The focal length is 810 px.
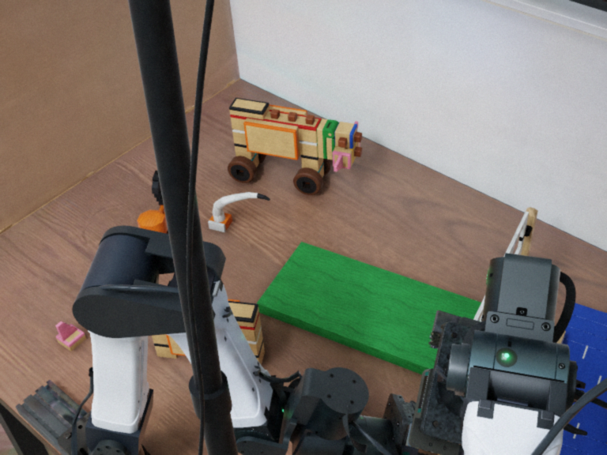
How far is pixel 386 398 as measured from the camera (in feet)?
3.768

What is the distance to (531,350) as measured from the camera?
1.834ft

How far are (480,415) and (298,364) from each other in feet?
2.232

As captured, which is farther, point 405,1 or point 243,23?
point 243,23

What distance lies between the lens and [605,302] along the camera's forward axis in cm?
125.3

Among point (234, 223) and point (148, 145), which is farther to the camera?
point (148, 145)

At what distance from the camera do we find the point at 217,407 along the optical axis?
0.623m

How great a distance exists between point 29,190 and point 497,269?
1.025 m

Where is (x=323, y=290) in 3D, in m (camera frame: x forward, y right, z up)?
(1.272, 0.032, -0.098)

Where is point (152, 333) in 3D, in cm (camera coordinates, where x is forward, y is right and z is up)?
(76.3, -14.2, -10.0)

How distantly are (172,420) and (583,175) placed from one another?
2.392ft

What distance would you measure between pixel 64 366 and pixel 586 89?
0.875 m

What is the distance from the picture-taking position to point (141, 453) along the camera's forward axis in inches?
40.16

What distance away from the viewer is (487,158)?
1.394 metres

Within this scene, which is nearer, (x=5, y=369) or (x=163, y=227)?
(x=5, y=369)

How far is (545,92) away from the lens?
123.6cm

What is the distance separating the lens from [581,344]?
1.194 m
